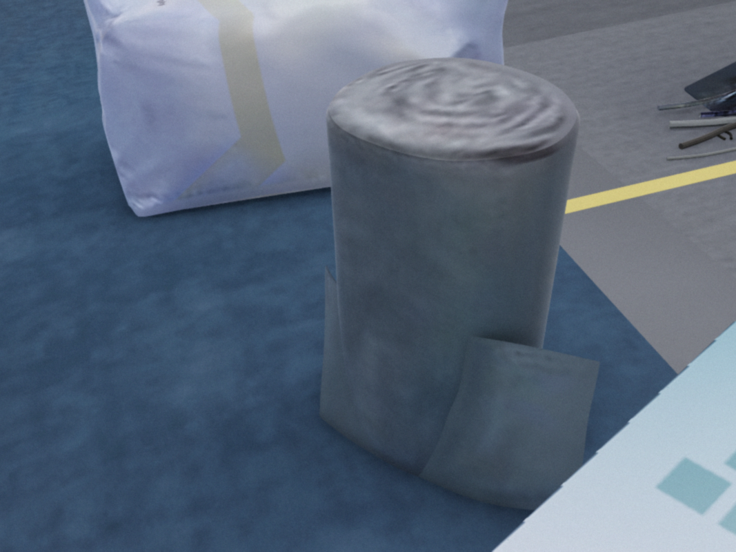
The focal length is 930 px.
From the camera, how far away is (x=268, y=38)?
418 mm

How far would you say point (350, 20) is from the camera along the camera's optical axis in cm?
42.1

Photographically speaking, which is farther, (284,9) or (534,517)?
(284,9)

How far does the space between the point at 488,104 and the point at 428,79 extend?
2.4 centimetres

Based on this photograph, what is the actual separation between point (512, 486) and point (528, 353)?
0.056 meters

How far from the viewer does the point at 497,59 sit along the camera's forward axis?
449mm

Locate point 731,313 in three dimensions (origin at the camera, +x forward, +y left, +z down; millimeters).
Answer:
(1532, -596, 62)

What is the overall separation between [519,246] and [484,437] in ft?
0.229

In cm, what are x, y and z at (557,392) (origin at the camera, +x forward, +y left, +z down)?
(28.0, -5.7, 3.5)

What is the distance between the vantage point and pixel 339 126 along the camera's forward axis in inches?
10.35

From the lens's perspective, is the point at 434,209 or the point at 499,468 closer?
the point at 434,209

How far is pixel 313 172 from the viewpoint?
18.36 inches

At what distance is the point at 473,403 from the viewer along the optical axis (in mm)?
293

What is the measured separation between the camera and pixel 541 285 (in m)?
0.280

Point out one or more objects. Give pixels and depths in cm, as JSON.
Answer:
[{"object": "grey rolled cloth", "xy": [433, 275], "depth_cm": 26.8}]

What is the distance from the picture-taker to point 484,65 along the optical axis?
291 mm

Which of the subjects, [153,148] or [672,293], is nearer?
[153,148]

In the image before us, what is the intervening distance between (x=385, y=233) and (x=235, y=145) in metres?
0.197
